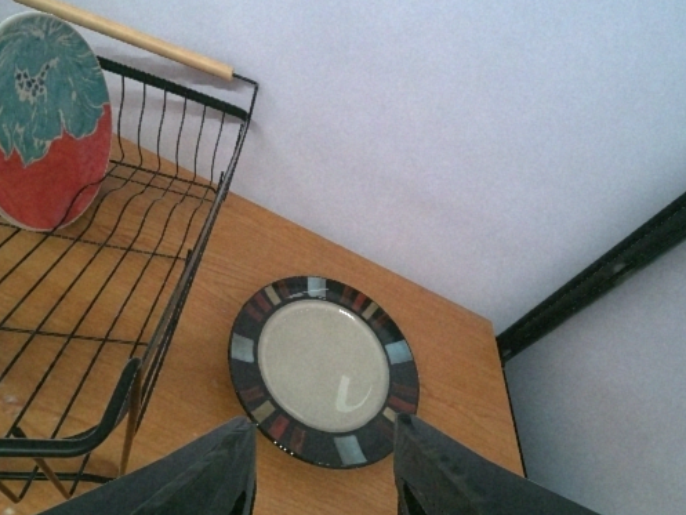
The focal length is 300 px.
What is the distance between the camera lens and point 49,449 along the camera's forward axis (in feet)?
0.284

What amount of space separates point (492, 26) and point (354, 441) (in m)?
0.455

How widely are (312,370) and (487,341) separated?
31.6 centimetres

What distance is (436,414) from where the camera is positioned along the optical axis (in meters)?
0.378

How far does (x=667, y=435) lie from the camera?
32.4cm

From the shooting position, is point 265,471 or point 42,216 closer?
point 265,471

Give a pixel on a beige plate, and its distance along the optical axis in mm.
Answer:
[304, 352], 356 mm

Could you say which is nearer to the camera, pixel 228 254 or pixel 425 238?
pixel 228 254

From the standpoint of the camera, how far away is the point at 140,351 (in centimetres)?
29.2

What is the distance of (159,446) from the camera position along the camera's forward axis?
25.0 cm

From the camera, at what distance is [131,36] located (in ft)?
1.144

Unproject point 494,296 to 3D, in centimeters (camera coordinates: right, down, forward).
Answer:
(25.3, 6.1, 52.9)

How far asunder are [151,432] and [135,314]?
0.400ft

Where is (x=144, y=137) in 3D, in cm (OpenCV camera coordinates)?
(-35.9, -21.8, 51.3)

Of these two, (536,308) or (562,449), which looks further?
(536,308)

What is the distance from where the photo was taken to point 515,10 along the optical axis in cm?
31.7

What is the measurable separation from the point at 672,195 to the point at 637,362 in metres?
0.205

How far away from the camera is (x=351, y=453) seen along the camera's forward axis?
0.286 meters
